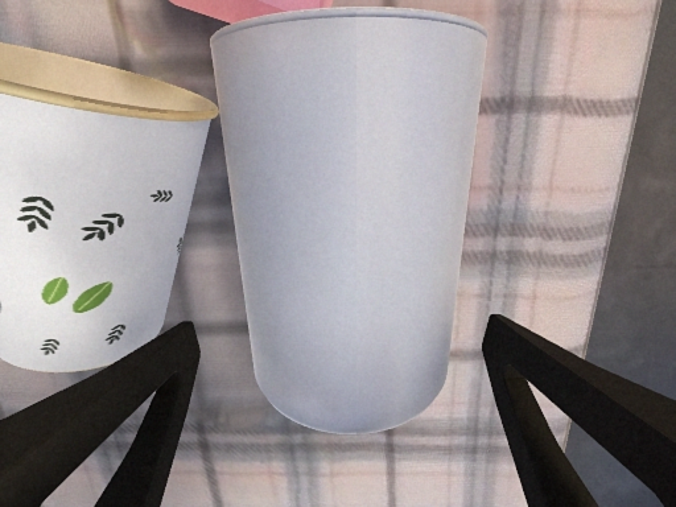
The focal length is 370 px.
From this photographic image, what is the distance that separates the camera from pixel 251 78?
7.7cm

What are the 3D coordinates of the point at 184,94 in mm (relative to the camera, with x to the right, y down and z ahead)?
(-54, -56, 129)

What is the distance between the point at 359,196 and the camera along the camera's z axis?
78 mm

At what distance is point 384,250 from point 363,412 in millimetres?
46

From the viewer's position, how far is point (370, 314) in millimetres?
89

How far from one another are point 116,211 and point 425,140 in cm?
7.7

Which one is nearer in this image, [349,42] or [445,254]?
[349,42]

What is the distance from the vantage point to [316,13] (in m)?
0.067

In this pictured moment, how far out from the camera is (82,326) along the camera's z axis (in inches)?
4.19

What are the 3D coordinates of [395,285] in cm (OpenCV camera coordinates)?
(1.4, 0.8, 8.7)

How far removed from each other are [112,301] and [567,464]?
12.7 centimetres

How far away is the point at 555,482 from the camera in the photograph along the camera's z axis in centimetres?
8.5

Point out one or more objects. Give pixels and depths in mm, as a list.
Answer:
- white cup [309,188]: 79 mm

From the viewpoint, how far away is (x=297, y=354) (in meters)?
0.096

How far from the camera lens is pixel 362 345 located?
9.2cm

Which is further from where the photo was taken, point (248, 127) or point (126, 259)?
point (126, 259)

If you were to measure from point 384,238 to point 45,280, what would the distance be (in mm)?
88

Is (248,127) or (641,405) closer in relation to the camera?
(641,405)
